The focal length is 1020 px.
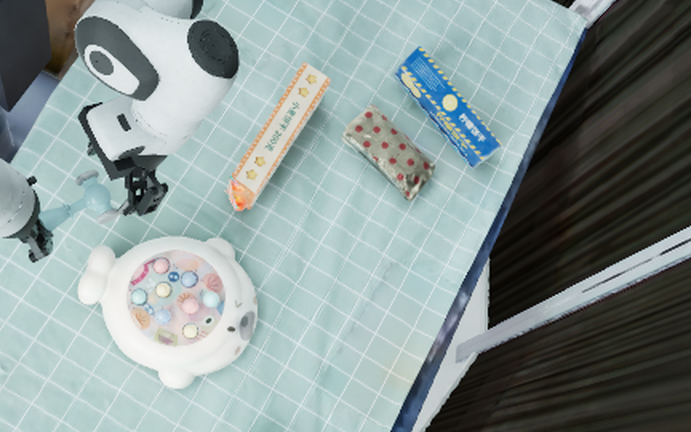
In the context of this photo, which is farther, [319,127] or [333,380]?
[319,127]

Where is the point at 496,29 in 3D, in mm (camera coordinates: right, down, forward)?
(258, -318, 1750)

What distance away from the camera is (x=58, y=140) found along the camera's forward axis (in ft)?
4.99

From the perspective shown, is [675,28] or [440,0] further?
[440,0]

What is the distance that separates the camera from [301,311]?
153.1 centimetres

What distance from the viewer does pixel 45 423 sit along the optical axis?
1407 millimetres

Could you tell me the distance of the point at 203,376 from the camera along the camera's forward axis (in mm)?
1474

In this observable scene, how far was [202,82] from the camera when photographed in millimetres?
1114

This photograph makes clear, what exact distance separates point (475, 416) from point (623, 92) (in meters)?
0.63

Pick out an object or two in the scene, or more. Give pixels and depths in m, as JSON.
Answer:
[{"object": "mole game", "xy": [175, 304], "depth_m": 1.447}, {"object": "blue long box", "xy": [419, 71], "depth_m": 1.641}, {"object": "blue toy hammer", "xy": [91, 197], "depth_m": 1.384}, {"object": "red-dotted package", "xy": [399, 152], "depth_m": 1.596}]

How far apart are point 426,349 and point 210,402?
33.8 centimetres

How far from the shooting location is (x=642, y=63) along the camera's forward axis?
1649 mm

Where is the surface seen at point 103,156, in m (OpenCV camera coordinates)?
(-0.289, -0.071, 1.209)

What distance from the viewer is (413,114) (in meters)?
1.67

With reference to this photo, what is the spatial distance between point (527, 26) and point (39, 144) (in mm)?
838

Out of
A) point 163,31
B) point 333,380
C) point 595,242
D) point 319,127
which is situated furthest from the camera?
point 595,242

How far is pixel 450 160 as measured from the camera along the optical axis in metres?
1.66

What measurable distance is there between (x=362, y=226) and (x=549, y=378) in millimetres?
379
